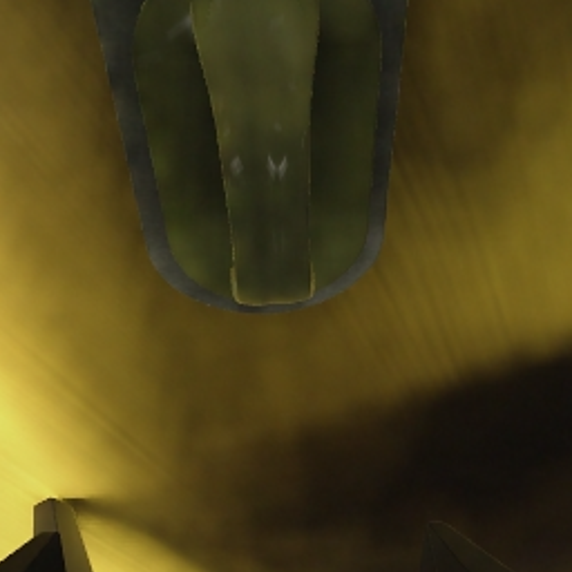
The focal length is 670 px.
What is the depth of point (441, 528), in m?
0.103
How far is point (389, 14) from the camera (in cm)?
16.7
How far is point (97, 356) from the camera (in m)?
0.284
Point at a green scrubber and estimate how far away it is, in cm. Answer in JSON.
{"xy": [287, 43], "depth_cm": 15.4}
